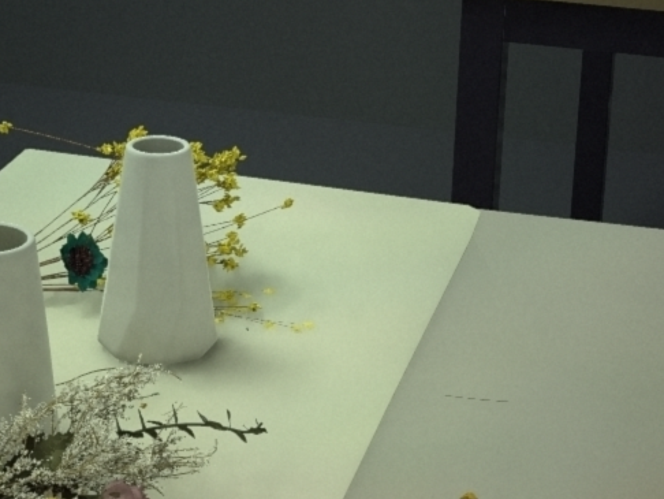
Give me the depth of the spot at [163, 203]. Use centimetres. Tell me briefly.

Around 137 cm.

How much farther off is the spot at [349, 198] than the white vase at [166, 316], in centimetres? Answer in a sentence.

The spot at [349, 198] sits 32 cm further back.

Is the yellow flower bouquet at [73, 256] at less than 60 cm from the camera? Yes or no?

no

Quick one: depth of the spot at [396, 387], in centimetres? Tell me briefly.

About 138 cm from the camera.

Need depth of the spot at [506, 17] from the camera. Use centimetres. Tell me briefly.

Approximately 250 cm.

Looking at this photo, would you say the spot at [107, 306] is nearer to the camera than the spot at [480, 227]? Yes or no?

yes

